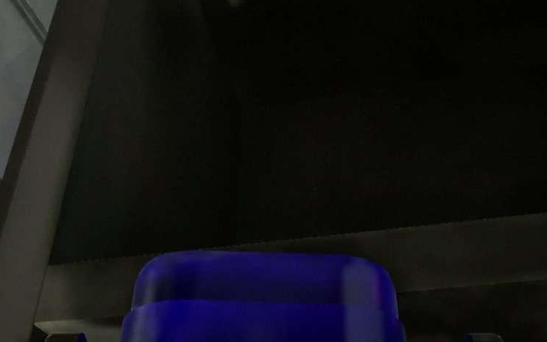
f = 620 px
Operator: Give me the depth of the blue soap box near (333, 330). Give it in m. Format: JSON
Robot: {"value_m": 0.13}
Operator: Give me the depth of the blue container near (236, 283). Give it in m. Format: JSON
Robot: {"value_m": 0.13}
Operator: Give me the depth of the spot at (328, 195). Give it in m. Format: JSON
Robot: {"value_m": 0.42}
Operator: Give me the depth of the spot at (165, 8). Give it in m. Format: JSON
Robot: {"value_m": 0.33}
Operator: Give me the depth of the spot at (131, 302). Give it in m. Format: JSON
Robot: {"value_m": 0.17}
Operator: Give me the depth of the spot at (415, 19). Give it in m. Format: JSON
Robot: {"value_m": 0.41}
